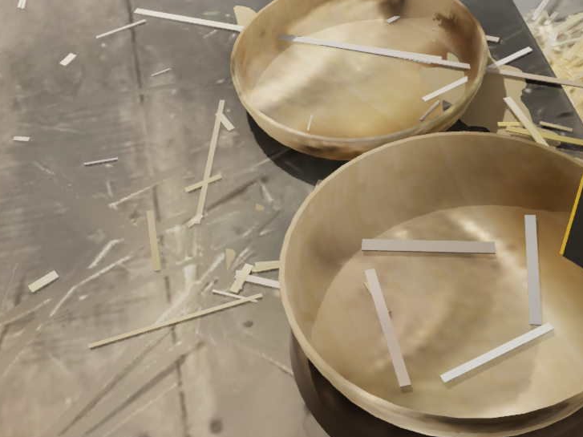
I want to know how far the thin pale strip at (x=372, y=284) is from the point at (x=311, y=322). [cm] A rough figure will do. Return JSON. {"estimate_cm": 3}
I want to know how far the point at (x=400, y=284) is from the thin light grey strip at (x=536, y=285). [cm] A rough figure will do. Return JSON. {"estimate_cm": 6}
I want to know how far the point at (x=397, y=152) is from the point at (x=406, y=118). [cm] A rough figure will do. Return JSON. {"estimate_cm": 17}
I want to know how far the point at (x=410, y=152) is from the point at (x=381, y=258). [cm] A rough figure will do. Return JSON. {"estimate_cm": 5}
